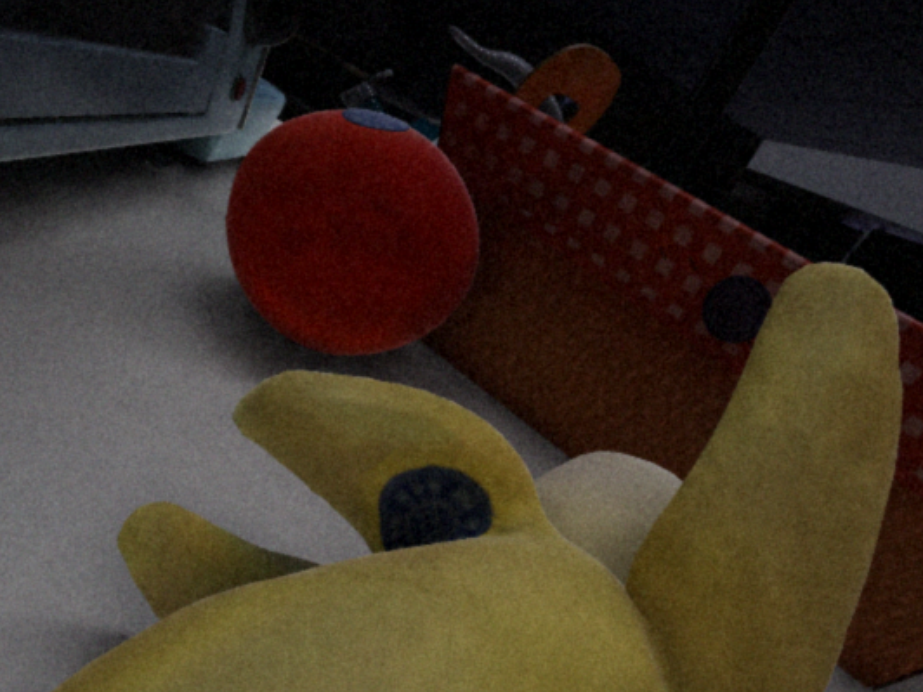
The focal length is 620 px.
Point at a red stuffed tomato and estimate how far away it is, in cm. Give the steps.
Position in the image: (392, 219)
Opposite edges: (227, 232), (478, 232)
Apparent size = 478 - 227 = 251 px
Real size ~ 7.7 cm
Distance = focal length * real size / apparent size = 620 * 7.7 / 251 = 19.0 cm
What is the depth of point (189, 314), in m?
0.196
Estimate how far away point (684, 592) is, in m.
0.072
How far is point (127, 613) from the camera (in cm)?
10.2
